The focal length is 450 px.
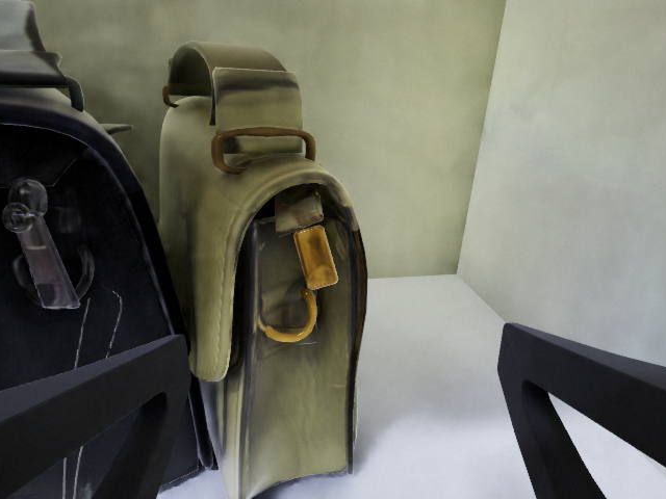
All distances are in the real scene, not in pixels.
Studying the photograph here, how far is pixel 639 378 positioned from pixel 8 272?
156 millimetres

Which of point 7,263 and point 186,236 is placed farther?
point 186,236

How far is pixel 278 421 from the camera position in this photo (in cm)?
18.1

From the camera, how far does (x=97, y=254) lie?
0.495ft

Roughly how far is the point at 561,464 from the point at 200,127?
0.180 meters

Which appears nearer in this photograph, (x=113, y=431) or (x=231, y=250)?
(x=231, y=250)

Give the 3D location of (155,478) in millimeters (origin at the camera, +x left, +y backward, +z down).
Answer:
(37, -95, 48)

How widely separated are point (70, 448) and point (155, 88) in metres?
0.291

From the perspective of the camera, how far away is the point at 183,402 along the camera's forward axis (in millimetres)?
109

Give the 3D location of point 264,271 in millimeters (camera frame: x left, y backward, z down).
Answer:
(22, -145, 7)

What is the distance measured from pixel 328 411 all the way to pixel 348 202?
0.320 feet

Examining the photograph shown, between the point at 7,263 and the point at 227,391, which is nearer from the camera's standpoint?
the point at 7,263

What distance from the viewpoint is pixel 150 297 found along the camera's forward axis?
0.160 metres

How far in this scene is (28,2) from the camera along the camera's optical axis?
0.178 metres

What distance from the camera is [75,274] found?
150 millimetres

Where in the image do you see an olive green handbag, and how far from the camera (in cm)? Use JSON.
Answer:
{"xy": [258, 314], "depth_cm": 14.9}

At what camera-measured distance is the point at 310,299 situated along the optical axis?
0.520 ft

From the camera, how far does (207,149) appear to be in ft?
0.561
